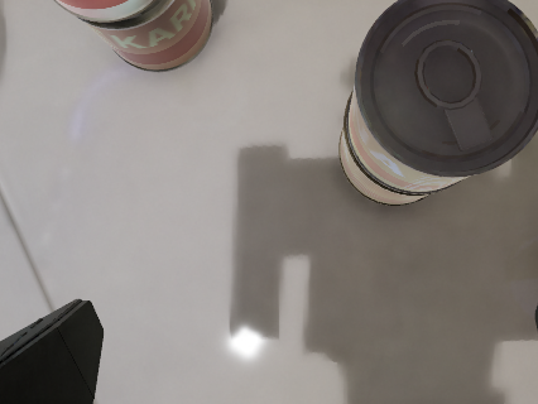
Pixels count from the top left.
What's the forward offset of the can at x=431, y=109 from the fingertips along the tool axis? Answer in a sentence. The approach depth from the fingertips to the can at x=431, y=109 is about 3.1 inches.
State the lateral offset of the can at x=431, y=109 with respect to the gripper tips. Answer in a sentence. To be in line with the can at x=431, y=109, the fingertips should slide 1.4 inches right.
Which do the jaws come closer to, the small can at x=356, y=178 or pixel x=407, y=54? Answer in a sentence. Of the small can at x=356, y=178 and pixel x=407, y=54, the one with less distance to the fingertips is pixel x=407, y=54.
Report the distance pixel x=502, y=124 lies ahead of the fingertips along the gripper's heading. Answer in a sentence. Pixel x=502, y=124 lies ahead of the gripper tips, along the gripper axis, by 2.9 inches.
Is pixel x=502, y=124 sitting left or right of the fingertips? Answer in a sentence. In this image, pixel x=502, y=124 sits on the gripper's right.
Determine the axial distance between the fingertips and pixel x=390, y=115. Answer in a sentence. Pixel x=390, y=115 lies ahead of the gripper tips, along the gripper axis, by 3.0 inches.
